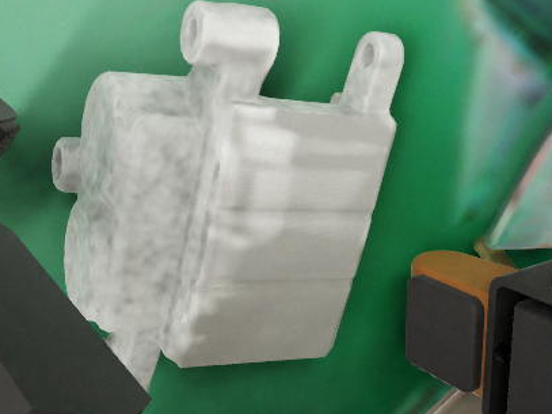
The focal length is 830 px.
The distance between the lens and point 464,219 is 22.3 cm.
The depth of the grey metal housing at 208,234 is 18.2 cm.
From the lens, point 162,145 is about 17.6 cm away.
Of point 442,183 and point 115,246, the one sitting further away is point 442,183.
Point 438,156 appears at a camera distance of 21.7 cm.
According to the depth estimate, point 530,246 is 21.5 cm from the camera.
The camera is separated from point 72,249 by 20.7 cm.
